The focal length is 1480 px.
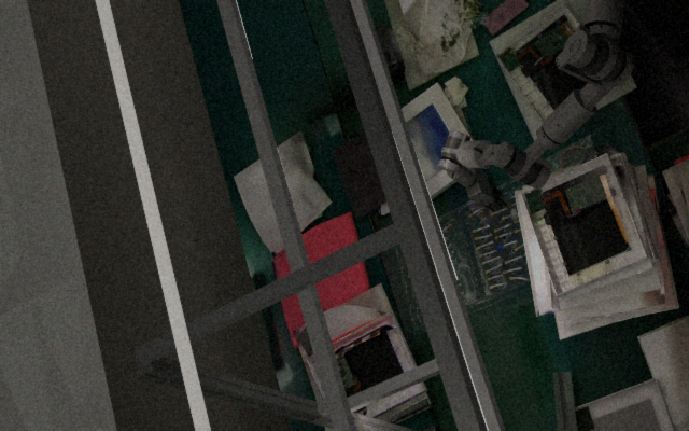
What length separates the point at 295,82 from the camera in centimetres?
476.2

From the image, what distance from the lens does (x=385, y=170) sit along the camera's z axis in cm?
280.6

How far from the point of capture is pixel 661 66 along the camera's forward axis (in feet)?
14.679

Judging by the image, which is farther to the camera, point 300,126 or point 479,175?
point 300,126

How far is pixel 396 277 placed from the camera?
440.5 cm

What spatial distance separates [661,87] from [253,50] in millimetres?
1334

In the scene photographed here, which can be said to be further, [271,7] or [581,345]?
[271,7]

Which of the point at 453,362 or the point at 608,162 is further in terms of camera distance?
the point at 608,162

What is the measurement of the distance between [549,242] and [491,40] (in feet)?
2.796

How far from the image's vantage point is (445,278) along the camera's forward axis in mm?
3586

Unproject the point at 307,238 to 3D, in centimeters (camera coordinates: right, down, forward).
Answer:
(-11.5, 7.1, 456.3)

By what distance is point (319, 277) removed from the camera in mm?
2829

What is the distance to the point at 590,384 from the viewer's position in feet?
13.219

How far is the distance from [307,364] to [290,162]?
0.657 metres

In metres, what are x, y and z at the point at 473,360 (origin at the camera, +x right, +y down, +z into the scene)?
(0.304, 0.342, 3.495)

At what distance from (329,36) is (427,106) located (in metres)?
0.484

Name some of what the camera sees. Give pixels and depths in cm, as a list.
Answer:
- grey metal rail [292, 406]: 348.1 cm

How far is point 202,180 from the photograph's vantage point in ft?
18.820
